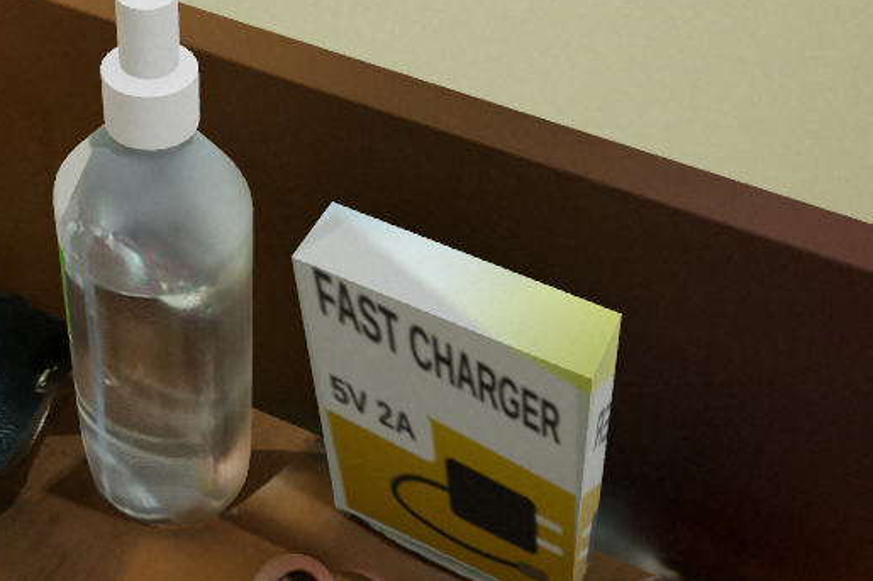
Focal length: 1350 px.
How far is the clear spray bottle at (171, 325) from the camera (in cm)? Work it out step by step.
Physical size ≈ 5.5 cm
Endpoints: (68, 325), (252, 325)
Size in pixels = 252 − 68 = 184 px
Distance = focal length × physical size ÷ size in pixels = 1350 × 5.5 ÷ 184 = 40.4 cm
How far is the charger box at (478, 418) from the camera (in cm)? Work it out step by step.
Physical size ≈ 9.0 cm
Endpoints: (308, 352), (603, 467)
Size in pixels = √((603 − 308)² + (467 − 352)²) = 317 px
Distance = focal length × physical size ÷ size in pixels = 1350 × 9.0 ÷ 317 = 38.3 cm
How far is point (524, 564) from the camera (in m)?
0.422
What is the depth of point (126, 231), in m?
0.367
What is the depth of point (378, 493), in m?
0.436
